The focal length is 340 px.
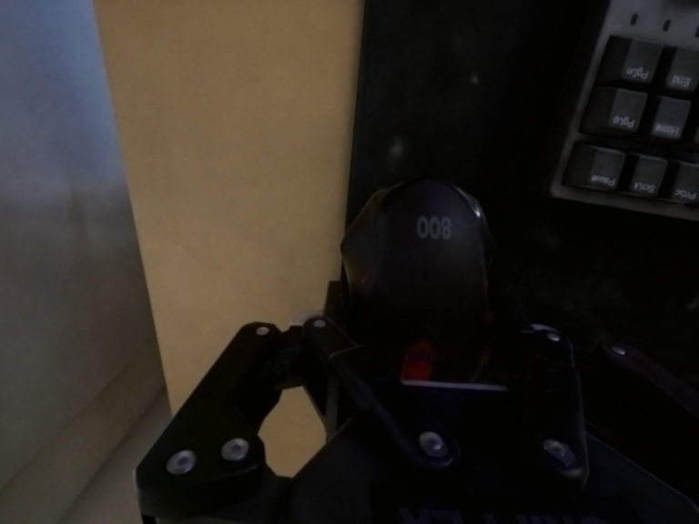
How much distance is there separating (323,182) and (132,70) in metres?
0.114

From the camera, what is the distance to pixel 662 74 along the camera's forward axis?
5.52 inches

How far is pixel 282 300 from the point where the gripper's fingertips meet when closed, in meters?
0.092

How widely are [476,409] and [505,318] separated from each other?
62mm

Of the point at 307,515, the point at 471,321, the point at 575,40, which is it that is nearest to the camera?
the point at 307,515

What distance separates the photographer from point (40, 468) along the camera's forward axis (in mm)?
579

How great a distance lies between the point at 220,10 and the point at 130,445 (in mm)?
932

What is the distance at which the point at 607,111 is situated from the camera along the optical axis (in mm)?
142

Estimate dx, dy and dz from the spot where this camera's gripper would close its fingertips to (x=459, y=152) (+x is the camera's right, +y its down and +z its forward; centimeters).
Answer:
(3.0, -7.7, 1.5)

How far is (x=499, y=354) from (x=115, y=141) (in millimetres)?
758

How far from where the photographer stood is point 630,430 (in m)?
0.108

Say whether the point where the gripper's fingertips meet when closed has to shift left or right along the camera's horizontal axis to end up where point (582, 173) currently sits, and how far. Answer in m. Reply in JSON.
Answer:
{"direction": "right", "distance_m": 0.074}

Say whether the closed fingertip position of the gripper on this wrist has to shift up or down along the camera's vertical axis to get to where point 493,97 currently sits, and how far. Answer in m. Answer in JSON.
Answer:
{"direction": "up", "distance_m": 0.102}

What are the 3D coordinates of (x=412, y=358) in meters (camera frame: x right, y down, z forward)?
(0.026, 0.040, 0.139)

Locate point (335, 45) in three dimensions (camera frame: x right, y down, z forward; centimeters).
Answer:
(-0.7, -10.9, 17.1)

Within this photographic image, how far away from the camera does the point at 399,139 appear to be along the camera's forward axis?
18.2cm

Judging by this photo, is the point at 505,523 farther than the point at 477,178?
No

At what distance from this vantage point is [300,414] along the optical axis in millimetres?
256

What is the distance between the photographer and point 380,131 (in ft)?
0.593

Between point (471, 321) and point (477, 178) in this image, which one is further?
point (477, 178)

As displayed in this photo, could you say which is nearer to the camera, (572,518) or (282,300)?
(572,518)

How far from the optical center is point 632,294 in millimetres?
210

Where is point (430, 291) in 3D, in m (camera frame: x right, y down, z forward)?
(0.030, 0.011, 0.127)

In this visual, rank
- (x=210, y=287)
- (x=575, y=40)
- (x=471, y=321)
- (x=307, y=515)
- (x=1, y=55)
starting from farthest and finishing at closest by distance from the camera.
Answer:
1. (x=1, y=55)
2. (x=210, y=287)
3. (x=575, y=40)
4. (x=471, y=321)
5. (x=307, y=515)

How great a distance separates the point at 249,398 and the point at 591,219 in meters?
0.205

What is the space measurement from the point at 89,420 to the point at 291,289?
2.429 ft

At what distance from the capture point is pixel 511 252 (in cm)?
20.3
